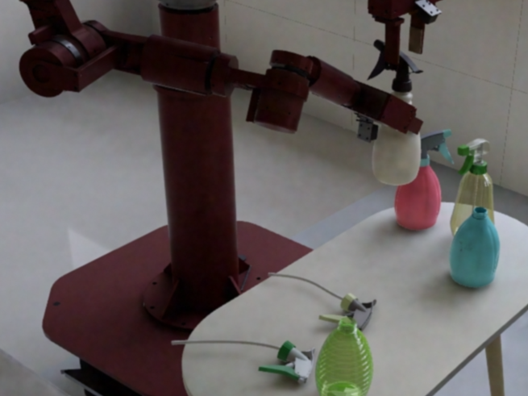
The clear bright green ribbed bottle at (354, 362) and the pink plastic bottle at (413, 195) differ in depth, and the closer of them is the clear bright green ribbed bottle.
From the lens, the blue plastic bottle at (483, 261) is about 1.6 metres away.
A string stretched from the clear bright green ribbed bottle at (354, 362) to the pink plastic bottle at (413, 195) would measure 0.5 metres.
